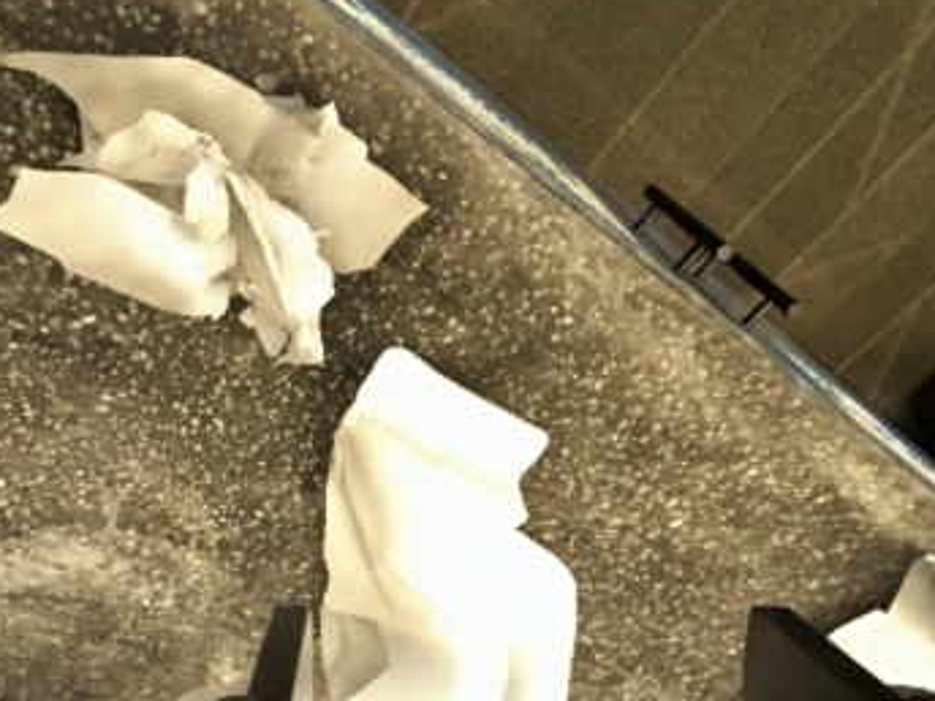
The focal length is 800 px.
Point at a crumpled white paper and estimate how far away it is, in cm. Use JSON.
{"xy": [441, 696], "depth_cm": 25.5}
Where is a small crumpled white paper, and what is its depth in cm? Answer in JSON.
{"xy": [202, 232], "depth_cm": 17.4}
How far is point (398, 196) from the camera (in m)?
0.20
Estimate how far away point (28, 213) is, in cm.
18.2
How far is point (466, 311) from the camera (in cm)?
25.0
